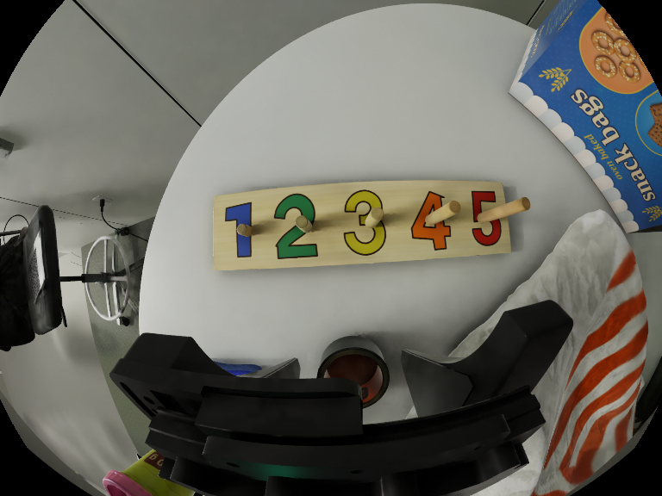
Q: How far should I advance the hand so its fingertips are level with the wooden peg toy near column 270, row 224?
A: about 1.9 inches
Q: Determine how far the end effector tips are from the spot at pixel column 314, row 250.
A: about 3.0 inches
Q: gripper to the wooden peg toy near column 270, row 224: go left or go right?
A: left
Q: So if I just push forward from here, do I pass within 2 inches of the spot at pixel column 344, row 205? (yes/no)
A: no
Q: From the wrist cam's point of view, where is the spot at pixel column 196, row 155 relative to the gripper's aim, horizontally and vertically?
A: left 5.0 inches, up 4.9 inches
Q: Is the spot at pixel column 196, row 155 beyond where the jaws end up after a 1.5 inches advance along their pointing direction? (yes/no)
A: yes
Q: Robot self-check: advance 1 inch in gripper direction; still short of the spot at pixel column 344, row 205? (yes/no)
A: yes
